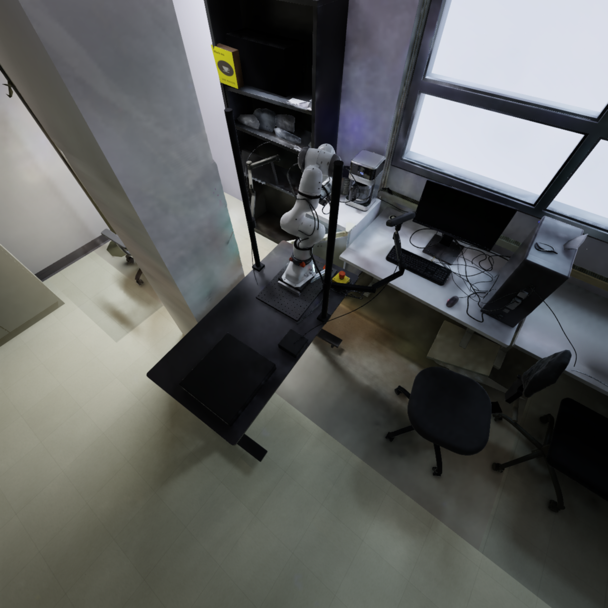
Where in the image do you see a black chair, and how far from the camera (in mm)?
[464, 427], 1773 mm

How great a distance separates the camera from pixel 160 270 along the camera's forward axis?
5.569 feet

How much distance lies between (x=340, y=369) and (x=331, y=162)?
1.62 meters

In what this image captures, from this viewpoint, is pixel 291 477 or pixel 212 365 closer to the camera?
pixel 212 365

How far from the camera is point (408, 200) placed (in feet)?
7.99

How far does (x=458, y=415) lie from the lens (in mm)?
1811

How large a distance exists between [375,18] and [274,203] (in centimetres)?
190.5

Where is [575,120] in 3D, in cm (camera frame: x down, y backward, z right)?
(-96.3, -157.8, 143.0)

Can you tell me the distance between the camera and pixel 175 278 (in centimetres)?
165.0

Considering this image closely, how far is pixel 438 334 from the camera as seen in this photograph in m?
2.65

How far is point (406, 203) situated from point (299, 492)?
2285 millimetres

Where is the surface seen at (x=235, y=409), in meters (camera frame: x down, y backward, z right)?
(0.486, -1.386, -0.317)

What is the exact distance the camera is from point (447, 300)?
79.90 inches

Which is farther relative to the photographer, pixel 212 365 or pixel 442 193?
pixel 442 193

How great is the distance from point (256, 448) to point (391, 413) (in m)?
1.03

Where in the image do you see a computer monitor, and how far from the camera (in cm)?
(449, 214), 203.2 cm

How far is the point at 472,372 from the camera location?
8.078 feet

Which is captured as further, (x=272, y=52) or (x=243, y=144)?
(x=243, y=144)

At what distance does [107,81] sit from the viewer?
3.247 ft

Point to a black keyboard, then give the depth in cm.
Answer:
[431, 270], 216.1 cm
